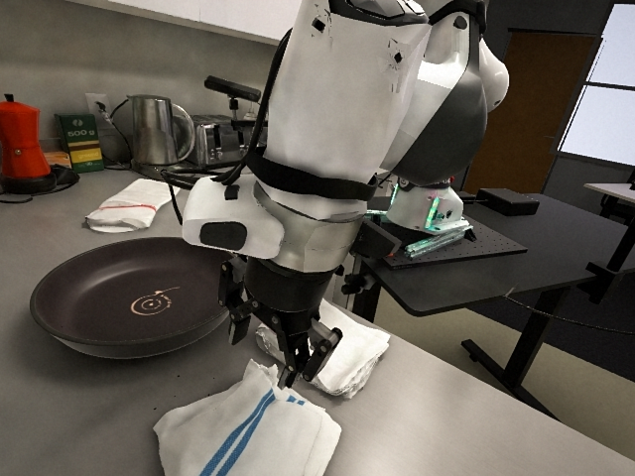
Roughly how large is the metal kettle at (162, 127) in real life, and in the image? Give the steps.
Real size ≈ 22.7 cm
Opposite edges: (158, 96), (167, 164)
Apparent size = √((167 - 158)² + (164 - 96)²) = 69 px
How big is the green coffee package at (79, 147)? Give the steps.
Real size ≈ 18.7 cm
Opposite edges: (73, 113), (84, 172)
Apparent size = √((84 - 73)² + (172 - 113)²) = 60 px
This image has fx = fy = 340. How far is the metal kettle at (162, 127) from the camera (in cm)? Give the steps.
Depth = focal length · real size / apparent size = 340 · 22.7 / 69 = 111.9 cm
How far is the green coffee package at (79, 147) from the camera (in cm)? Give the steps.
Depth = focal length · real size / apparent size = 340 · 18.7 / 60 = 106.0 cm
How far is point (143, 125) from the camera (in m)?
1.15
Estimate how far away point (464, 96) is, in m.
0.27
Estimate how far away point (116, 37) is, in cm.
113.8
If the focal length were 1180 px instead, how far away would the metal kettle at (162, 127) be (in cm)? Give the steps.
Depth = focal length · real size / apparent size = 1180 · 22.7 / 69 = 388.2 cm
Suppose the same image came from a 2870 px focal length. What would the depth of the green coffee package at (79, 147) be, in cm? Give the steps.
Depth = focal length · real size / apparent size = 2870 · 18.7 / 60 = 894.5 cm
